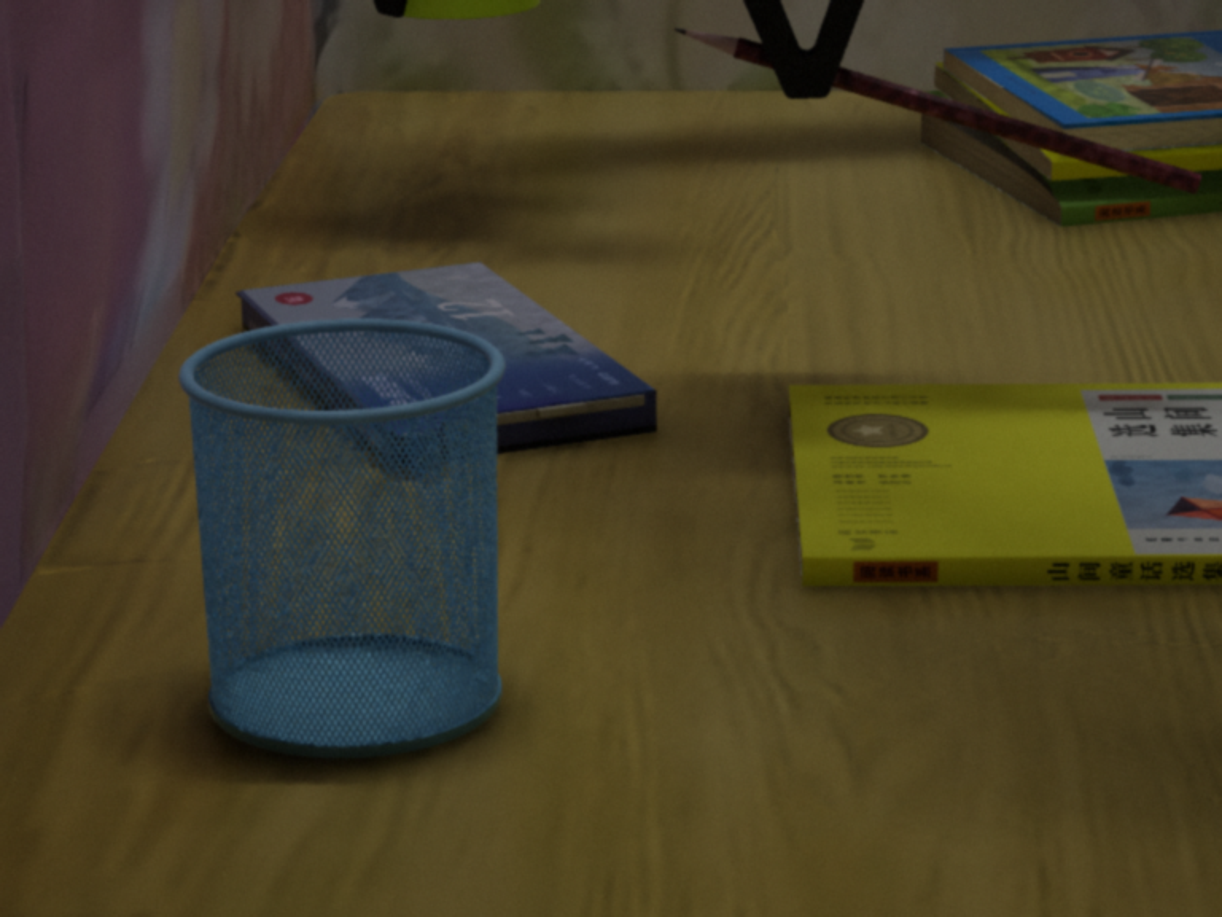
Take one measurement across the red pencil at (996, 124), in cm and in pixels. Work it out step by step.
Actual size ≈ 12.9 cm
Endpoints: (835, 76), (1199, 184)
Size in pixels = sqrt((1199 - 835)^2 + (184 - 76)^2) = 380 px
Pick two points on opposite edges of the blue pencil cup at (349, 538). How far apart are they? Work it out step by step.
Actual size ≈ 8.2 cm
Endpoints: (200, 538), (498, 538)
Size in pixels = 498 - 200 = 298 px
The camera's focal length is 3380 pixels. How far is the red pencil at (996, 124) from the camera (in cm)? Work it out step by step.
Depth = focal length * actual size / size in pixels = 3380 * 12.9 / 380 = 114.7 cm
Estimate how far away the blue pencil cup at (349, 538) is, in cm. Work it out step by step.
Depth = focal length * actual size / size in pixels = 3380 * 8.2 / 298 = 93.0 cm
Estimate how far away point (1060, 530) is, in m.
1.068
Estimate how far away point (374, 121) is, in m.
1.663
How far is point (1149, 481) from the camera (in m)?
1.110
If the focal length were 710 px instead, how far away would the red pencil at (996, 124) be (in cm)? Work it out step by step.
Depth = focal length * actual size / size in pixels = 710 * 12.9 / 380 = 24.1 cm
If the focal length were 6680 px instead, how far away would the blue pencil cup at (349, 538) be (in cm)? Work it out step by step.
Depth = focal length * actual size / size in pixels = 6680 * 8.2 / 298 = 183.8 cm
